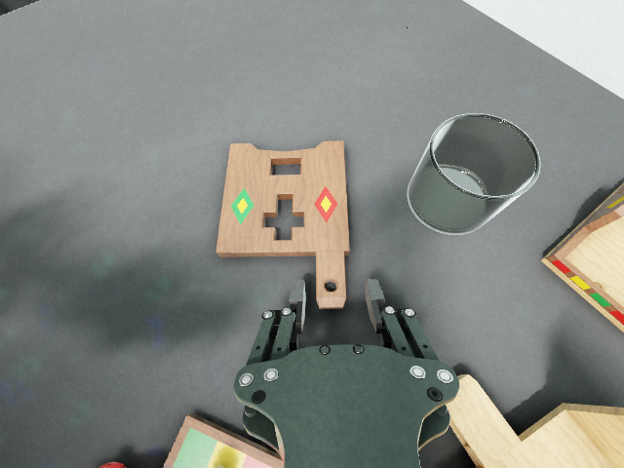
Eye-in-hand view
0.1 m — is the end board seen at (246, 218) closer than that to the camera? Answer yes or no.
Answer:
no
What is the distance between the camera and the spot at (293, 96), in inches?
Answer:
Estimated at 10.8 in.
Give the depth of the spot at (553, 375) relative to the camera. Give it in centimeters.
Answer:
Its depth is about 17.6 cm.
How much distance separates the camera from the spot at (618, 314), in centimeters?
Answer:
Close to 17.9 cm.
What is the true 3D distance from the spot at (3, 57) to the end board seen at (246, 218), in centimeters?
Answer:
Roughly 35.8 cm in a straight line.
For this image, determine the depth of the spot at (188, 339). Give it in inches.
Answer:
It's roughly 7.6 in from the lens.
